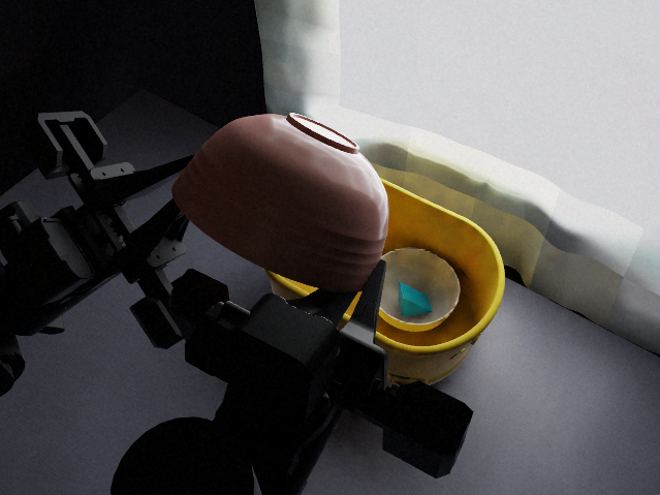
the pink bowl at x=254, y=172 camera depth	386 mm
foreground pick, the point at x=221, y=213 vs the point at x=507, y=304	The point at x=221, y=213
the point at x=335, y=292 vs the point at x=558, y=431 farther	The point at x=558, y=431
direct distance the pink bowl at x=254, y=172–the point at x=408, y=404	153 mm
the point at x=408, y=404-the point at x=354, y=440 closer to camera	The point at x=408, y=404
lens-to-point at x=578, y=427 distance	845 mm
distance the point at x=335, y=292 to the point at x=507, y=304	582 mm
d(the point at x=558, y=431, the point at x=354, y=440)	246 mm
